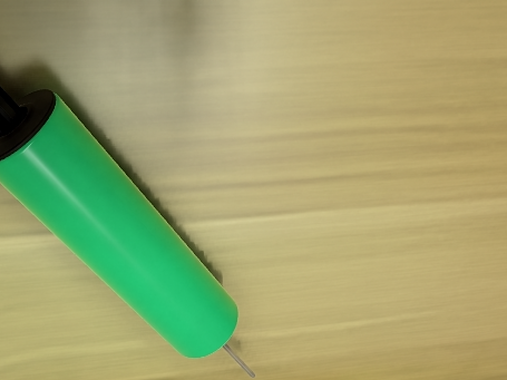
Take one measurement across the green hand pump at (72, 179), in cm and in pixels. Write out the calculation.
Physical span ~ 2.9 cm
Endpoints: (33, 214), (105, 151)
Span in pixels = sqrt((105 - 33)**2 + (214 - 151)**2) = 96 px
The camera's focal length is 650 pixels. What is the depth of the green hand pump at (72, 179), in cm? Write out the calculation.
Depth = focal length * physical span / span in pixels = 650 * 2.9 / 96 = 19.6 cm
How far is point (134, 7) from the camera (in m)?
0.190
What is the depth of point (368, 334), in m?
0.292
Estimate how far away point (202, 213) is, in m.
0.237
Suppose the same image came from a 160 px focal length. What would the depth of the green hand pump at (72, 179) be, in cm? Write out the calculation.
Depth = focal length * physical span / span in pixels = 160 * 2.9 / 96 = 4.8 cm
